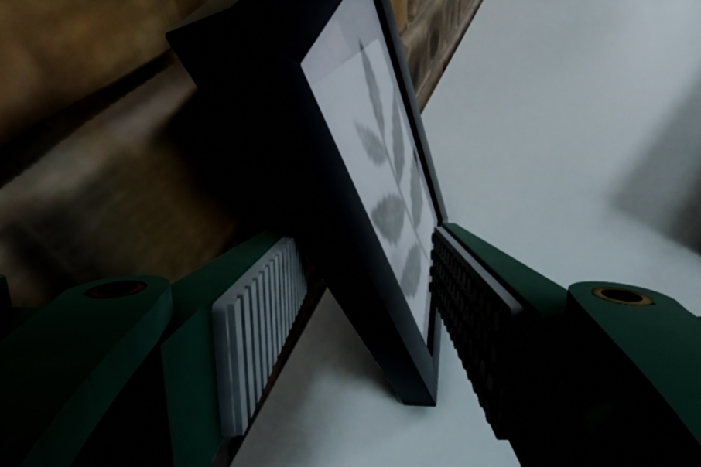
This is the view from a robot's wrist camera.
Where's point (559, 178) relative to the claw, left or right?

To line up with point (559, 178), the gripper must shift right.

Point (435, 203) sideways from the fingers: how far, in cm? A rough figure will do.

The lateral offset of point (435, 203) from the gripper fingertips is 4 cm to the right.

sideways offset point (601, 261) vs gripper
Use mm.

The sideways correction needed to align the end effector with point (601, 261) is 126 mm to the right.

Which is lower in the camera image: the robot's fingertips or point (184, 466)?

Point (184, 466) is lower in the camera image.

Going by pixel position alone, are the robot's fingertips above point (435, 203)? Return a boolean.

False.

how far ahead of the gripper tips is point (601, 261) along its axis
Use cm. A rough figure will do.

In the pointing direction, the distance still to close between the jaws and point (601, 261) is 9 cm.

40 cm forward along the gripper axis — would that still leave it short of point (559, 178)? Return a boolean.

false

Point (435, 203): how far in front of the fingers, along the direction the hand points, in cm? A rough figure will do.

The approach depth from the fingertips to point (435, 203) is about 9 cm.

